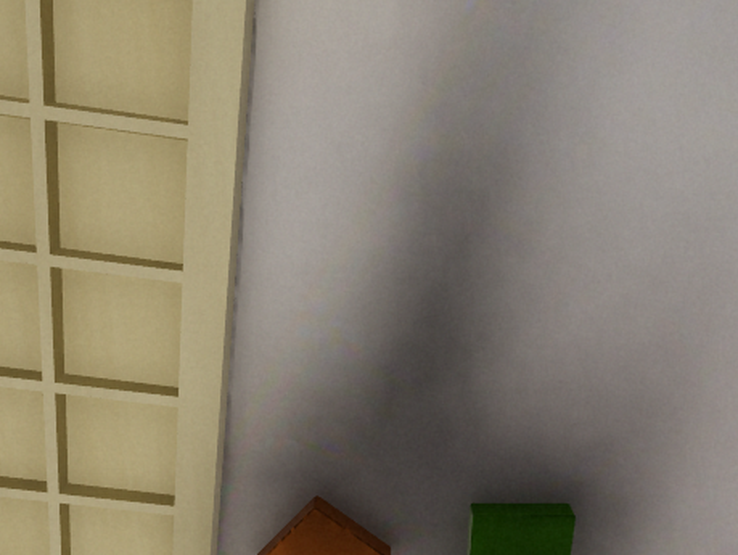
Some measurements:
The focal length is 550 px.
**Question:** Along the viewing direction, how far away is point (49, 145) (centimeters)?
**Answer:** about 10.6 centimeters

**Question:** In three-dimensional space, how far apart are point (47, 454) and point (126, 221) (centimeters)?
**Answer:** about 5.9 centimeters

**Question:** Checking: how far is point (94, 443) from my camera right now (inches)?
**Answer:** about 5.1 inches

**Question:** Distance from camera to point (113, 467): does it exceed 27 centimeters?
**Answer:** no

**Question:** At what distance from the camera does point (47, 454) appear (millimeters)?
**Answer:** about 126 millimeters

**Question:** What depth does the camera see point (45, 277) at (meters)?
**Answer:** about 0.113 meters

